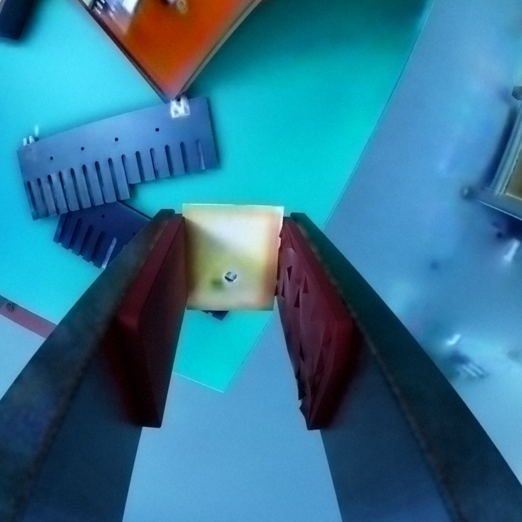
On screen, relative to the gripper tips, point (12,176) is higher.
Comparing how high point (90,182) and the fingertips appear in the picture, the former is higher.
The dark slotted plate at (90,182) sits 17.3 cm from the gripper's fingertips.
